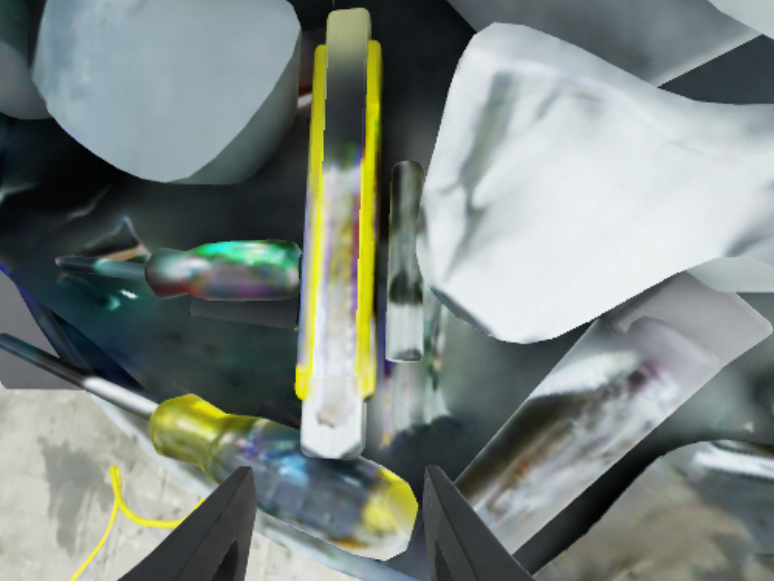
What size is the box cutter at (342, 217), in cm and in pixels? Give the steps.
True size ≈ 16.2 cm
Opposite edges: (332, 458), (351, 9)
Size in pixels = √((351 − 332)² + (458 − 9)²) = 449 px
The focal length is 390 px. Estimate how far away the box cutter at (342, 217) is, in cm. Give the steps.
Distance from the camera = focal length × true size / size in pixels = 390 × 16.2 / 449 = 14.1 cm
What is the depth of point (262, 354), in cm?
17.5
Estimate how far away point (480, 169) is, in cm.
10.4
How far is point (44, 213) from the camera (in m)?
0.183
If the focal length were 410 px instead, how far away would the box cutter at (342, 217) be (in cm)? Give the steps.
Distance from the camera = focal length × true size / size in pixels = 410 × 16.2 / 449 = 14.8 cm
